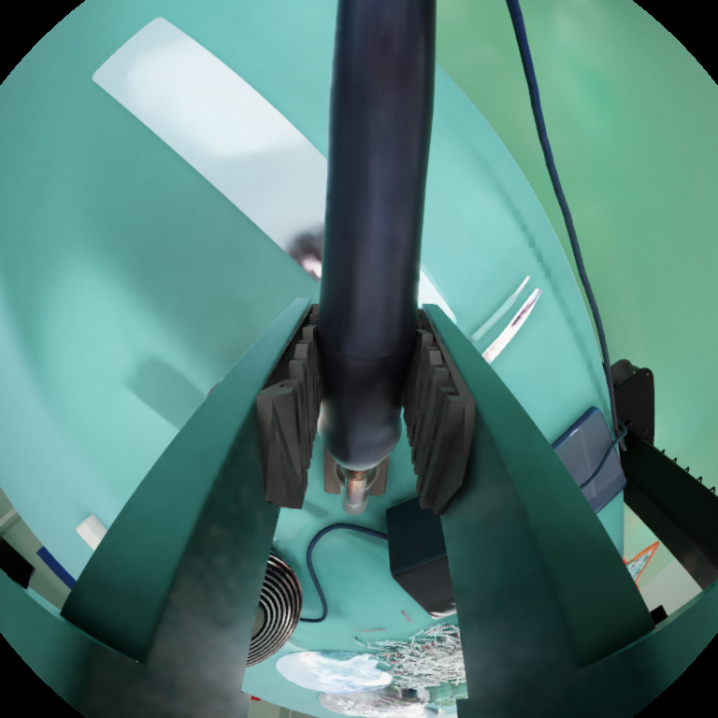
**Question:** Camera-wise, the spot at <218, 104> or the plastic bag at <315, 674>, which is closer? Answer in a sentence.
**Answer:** Of the two, the spot at <218, 104> and the plastic bag at <315, 674>, the one nearest the camera is the spot at <218, 104>.

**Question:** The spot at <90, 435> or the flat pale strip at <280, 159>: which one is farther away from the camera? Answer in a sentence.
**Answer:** When the spot at <90, 435> and the flat pale strip at <280, 159> are compared by camera distance, the farther is the spot at <90, 435>.

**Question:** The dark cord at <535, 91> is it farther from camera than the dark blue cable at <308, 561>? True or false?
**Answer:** False

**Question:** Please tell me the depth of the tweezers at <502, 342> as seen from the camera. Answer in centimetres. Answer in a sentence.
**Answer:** From where the picture was taken, the tweezers at <502, 342> is about 24.9 centimetres away.

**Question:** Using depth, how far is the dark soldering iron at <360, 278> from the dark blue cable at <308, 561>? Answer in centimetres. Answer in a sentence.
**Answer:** The distance separating the dark soldering iron at <360, 278> and the dark blue cable at <308, 561> is roughly 38.0 centimetres.

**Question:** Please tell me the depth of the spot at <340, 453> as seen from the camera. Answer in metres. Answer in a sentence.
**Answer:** Relative to the camera, the spot at <340, 453> sits at a depth of 0.083 metres.

